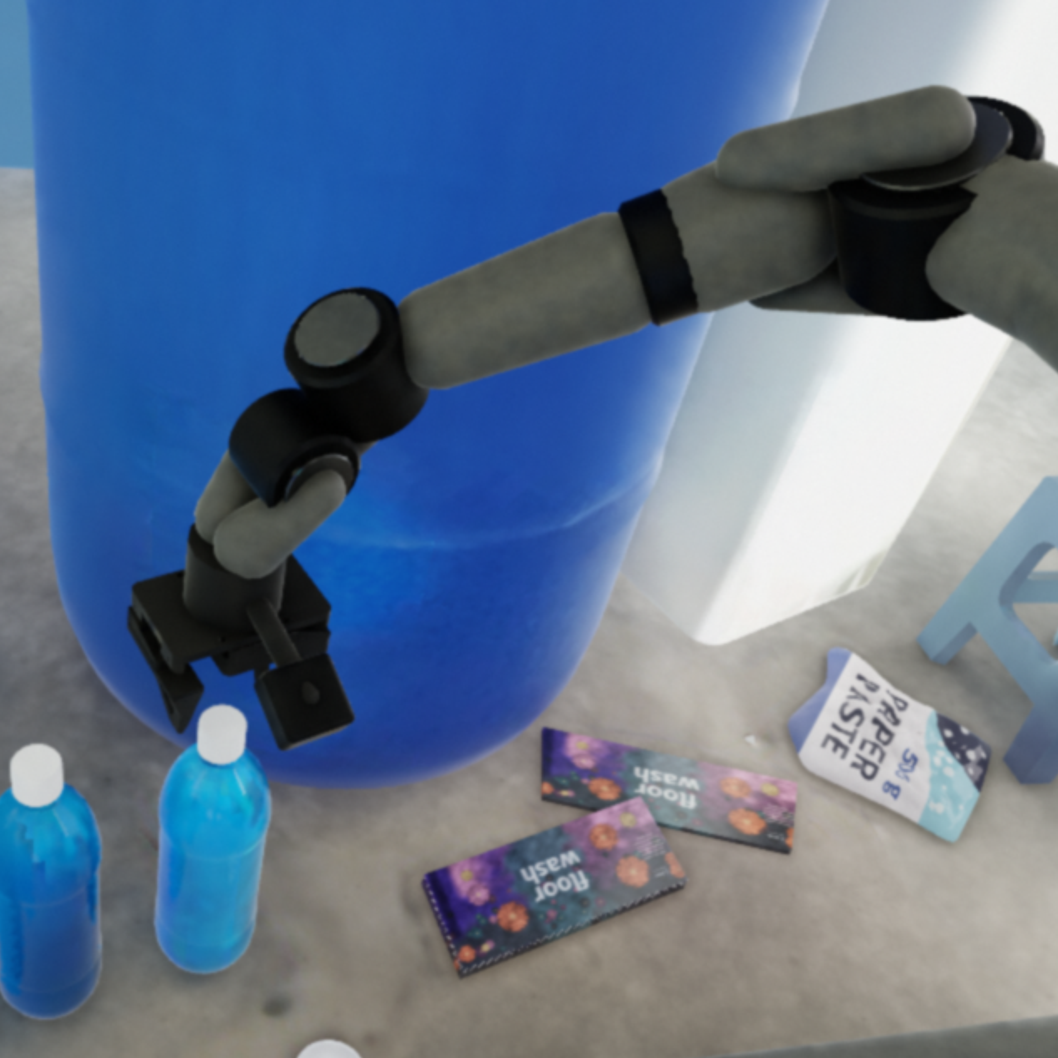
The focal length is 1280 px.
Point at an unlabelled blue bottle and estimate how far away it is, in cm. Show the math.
Position in the image: (211, 821)
Endpoints: (158, 856), (262, 861)
Apparent size = sqrt((262 - 158)**2 + (861 - 856)**2) = 104 px
Physical size ~ 7.2 cm
Depth = focal length * physical size / apparent size = 1280 * 7.2 / 104 = 88.6 cm
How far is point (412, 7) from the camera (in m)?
0.635
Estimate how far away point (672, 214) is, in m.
0.606
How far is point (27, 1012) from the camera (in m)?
0.911
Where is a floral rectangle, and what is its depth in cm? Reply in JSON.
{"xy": [602, 879], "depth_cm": 107.5}
